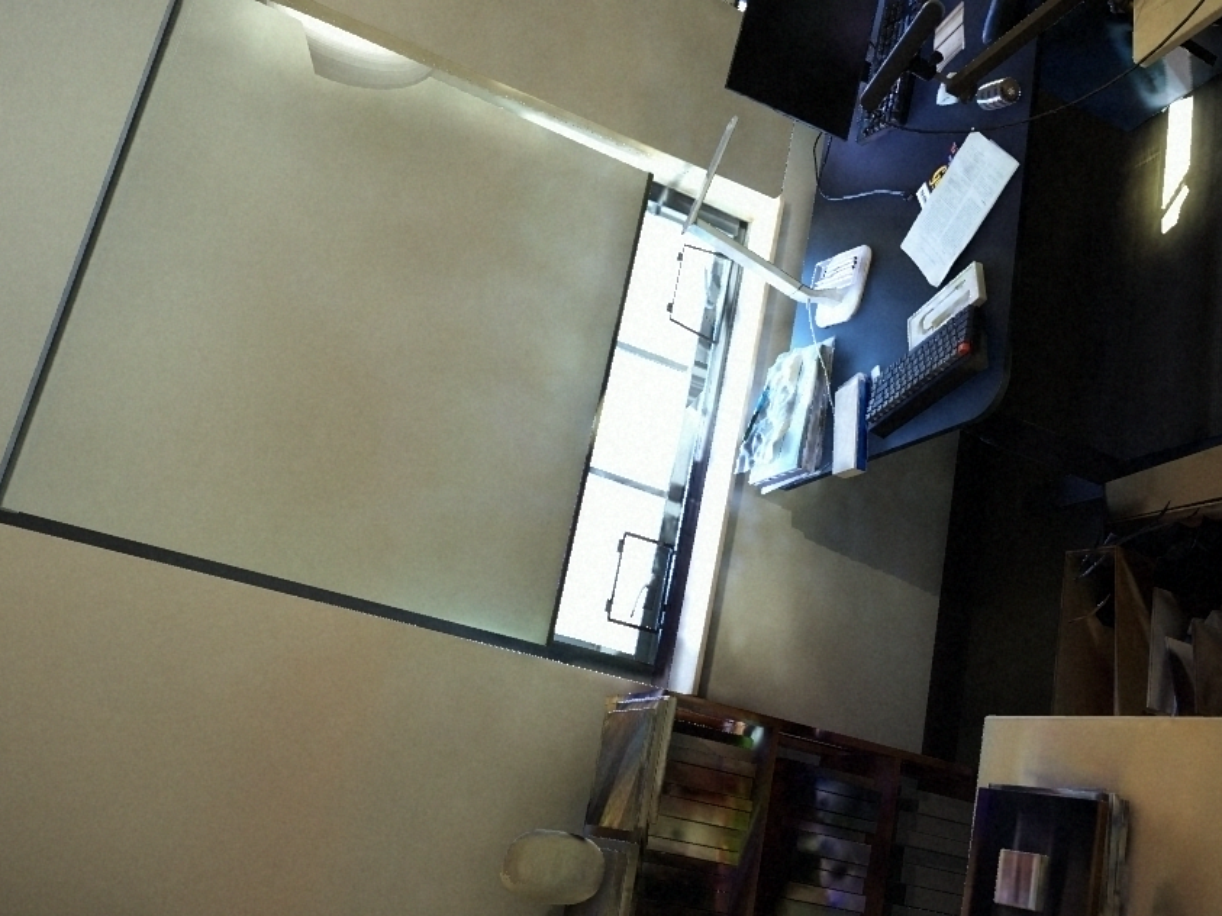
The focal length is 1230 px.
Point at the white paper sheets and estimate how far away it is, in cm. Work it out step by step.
Position in the image: (937, 222)
Endpoints: (919, 266), (997, 144)
Span in the image = sqrt((997 - 919)^2 + (266 - 144)^2) = 145 px
True span ≈ 28.1 cm
Depth = focal length * true span / span in the image = 1230 * 28.1 / 145 = 238.4 cm
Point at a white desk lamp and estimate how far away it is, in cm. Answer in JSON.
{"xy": [844, 297], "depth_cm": 275.6}
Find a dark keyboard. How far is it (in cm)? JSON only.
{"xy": [899, 397], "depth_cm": 234.9}
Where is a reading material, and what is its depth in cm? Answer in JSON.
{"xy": [796, 473], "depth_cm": 267.7}
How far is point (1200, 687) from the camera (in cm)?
204.7
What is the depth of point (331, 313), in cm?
265.0
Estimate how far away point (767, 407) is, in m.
2.841
